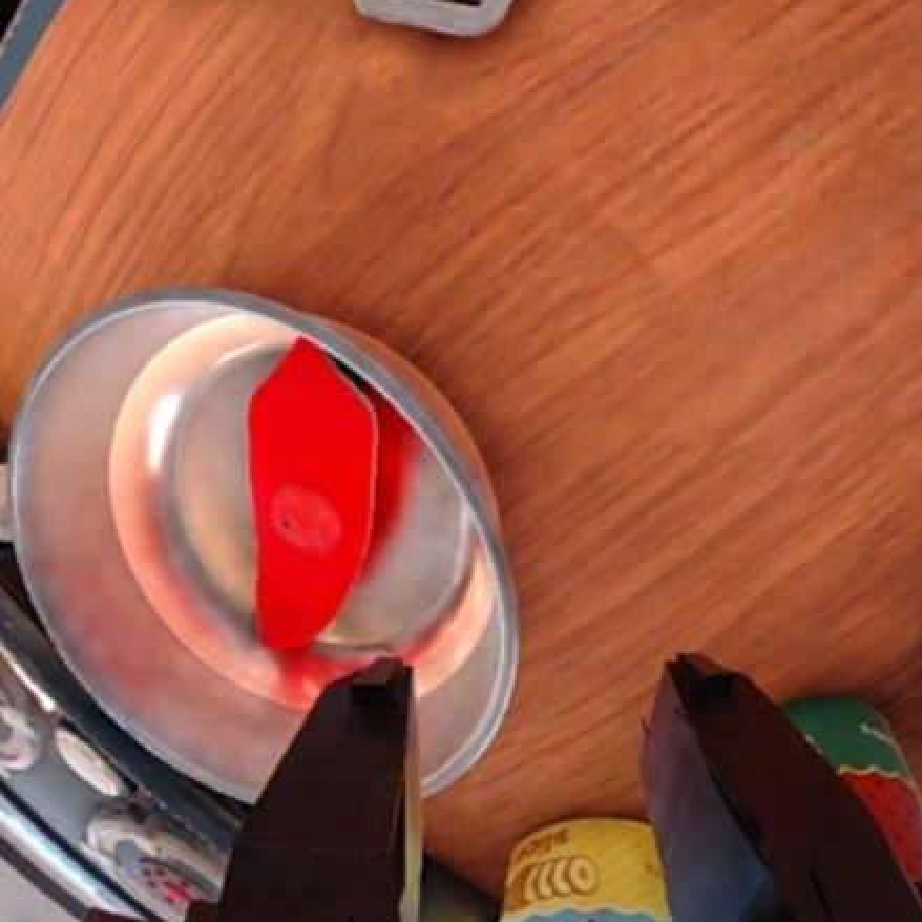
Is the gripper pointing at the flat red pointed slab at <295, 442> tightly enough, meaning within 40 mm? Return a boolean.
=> false
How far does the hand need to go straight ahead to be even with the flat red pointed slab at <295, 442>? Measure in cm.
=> 5.6
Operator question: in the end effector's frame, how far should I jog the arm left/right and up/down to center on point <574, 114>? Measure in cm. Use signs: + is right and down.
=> (1.1, -9.4)
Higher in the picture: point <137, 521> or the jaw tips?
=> point <137, 521>
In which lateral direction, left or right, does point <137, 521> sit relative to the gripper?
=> left
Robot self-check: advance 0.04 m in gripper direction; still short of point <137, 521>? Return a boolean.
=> true
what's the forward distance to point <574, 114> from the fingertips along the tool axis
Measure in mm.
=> 63
